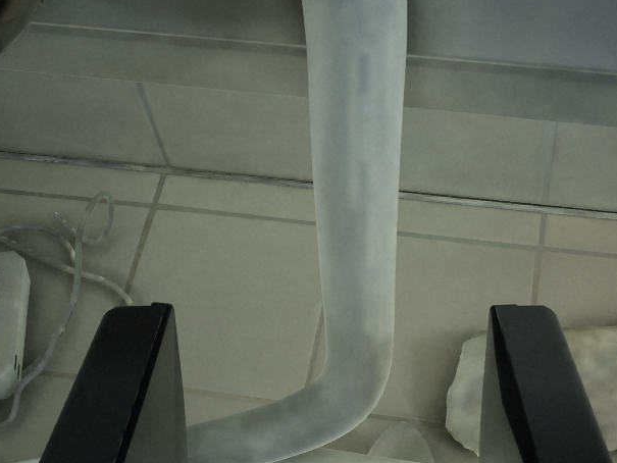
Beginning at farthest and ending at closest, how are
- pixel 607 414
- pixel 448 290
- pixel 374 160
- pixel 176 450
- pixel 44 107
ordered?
1. pixel 44 107
2. pixel 448 290
3. pixel 607 414
4. pixel 176 450
5. pixel 374 160

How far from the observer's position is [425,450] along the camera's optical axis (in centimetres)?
53.4

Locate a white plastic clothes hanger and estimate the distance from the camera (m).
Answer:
(259, 462), 0.134 m

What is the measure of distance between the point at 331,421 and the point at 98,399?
3.6 cm

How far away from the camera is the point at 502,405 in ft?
0.317

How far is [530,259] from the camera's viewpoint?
613 mm

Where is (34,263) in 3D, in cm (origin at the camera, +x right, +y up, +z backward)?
(-15.5, -1.8, -64.8)

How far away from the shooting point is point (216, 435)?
13.5cm

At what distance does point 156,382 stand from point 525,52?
4.5 centimetres

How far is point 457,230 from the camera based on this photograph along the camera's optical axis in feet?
2.059

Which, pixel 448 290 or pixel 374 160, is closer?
pixel 374 160

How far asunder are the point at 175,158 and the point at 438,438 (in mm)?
227

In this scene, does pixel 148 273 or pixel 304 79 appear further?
pixel 148 273

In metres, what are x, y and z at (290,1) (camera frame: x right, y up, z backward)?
(-0.001, 0.017, -0.083)

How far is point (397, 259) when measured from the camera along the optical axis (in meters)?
0.622

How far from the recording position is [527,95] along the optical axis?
0.297 ft

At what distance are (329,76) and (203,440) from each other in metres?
0.069

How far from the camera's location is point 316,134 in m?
0.085
